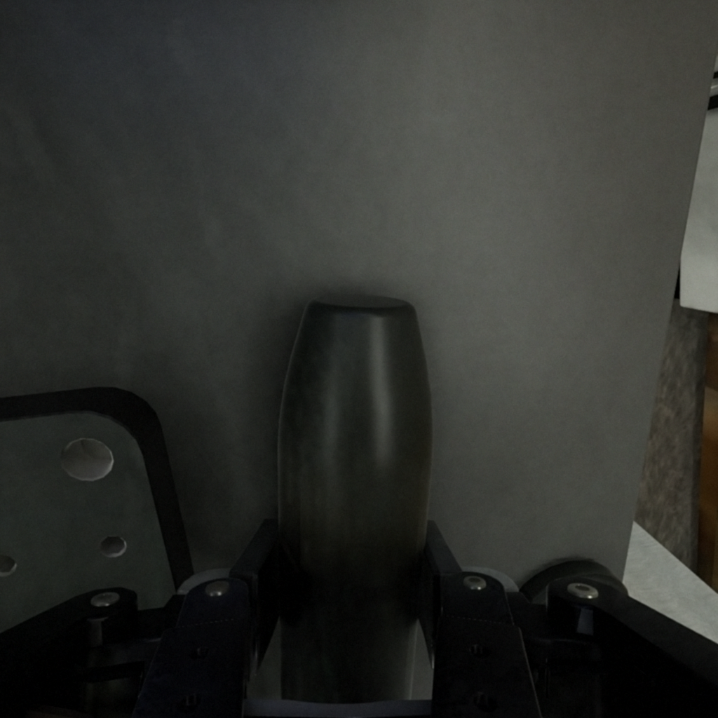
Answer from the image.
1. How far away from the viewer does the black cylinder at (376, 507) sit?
Around 0.089 m.
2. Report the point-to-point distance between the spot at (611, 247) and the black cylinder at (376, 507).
Around 0.105 m.
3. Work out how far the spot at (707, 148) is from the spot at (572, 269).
Around 1.236 m.
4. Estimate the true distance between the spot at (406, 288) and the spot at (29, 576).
Around 0.123 m.
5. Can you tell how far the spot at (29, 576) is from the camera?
Around 0.105 m.
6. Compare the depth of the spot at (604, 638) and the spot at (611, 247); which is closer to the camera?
The spot at (604, 638).
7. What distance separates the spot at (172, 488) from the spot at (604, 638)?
Around 0.108 m.
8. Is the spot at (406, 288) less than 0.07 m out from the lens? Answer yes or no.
No.
